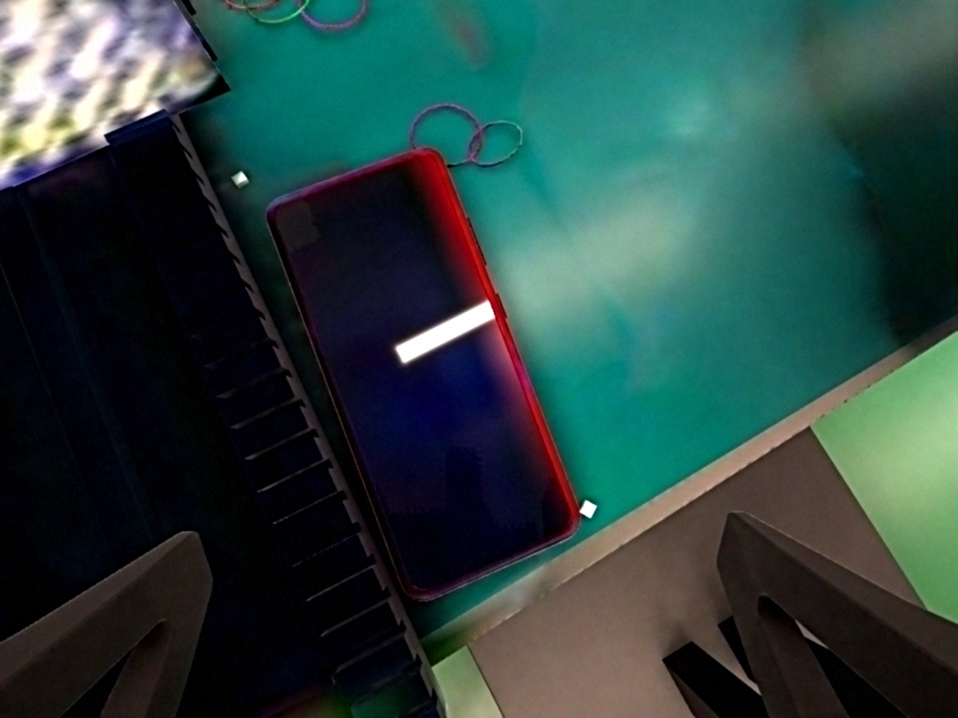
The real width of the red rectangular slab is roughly 0.075 m.
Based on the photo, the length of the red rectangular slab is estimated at 0.171 m.
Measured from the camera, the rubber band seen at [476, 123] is 0.250 m away.
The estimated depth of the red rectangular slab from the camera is 0.226 m.
